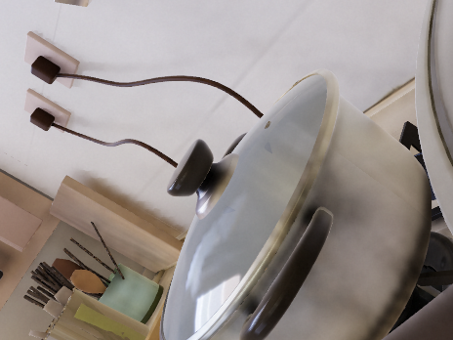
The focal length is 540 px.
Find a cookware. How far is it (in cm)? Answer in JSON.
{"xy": [222, 271], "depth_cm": 29.9}
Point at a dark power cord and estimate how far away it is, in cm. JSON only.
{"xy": [48, 69], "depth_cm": 82.7}
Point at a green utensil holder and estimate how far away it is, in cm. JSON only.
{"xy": [138, 289], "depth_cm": 125.9}
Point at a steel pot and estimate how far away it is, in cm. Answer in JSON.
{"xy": [351, 276], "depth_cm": 29.4}
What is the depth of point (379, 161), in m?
0.323
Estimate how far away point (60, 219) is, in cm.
141.6
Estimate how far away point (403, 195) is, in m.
0.320
